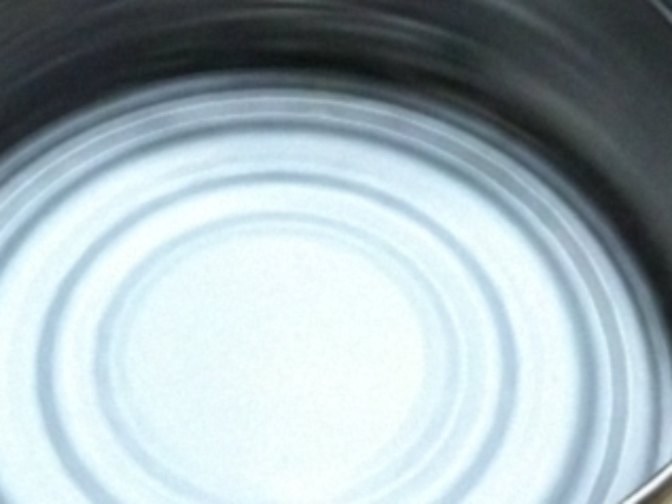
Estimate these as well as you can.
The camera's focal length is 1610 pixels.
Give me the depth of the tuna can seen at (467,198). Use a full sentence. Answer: The distance from the camera to the tuna can seen at (467,198) is 174 mm.
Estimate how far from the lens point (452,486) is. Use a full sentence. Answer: The depth of point (452,486) is 152 mm.
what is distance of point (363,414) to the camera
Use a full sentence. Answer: The distance between the lens and point (363,414) is 157 mm.
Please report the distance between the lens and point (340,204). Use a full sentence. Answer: The range from the camera to point (340,204) is 173 mm.
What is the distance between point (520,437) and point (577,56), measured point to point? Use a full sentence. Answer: From point (520,437) to point (577,56) it is 41 mm.
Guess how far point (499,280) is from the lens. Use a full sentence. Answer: From the lens, point (499,280) is about 168 mm away.
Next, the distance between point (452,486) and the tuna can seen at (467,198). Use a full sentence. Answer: The Euclidean distance from point (452,486) to the tuna can seen at (467,198) measures 36 mm.
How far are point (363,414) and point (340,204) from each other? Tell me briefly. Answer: Straight-line distance, point (363,414) to point (340,204): 27 mm.
